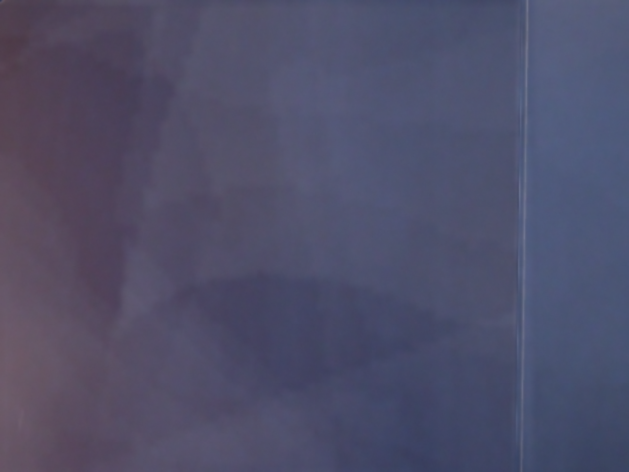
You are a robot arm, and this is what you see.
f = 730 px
Prompt: camera to point (475, 139) distance pls
In inches, please. Number only.
Response: 3.3

Prompt: closest to cam between point (566, 9) and point (122, 433)?
Response: point (566, 9)

Prompt: is point (12, 433) closer than 18 inches to the camera
(yes/no)
Response: yes

Prompt: i need the depth for point (149, 232)
In inches, please. Number only.
Response: 5.6

Prompt: What is the distance between the camera and point (525, 89) in inches? Number only.
Response: 3.2

Prompt: What's the distance to point (585, 74) from the camera position in inches? Number only.
Response: 3.5

Prompt: How much is the distance from point (566, 9) to point (122, 433) in inches? Number only.
Response: 4.7

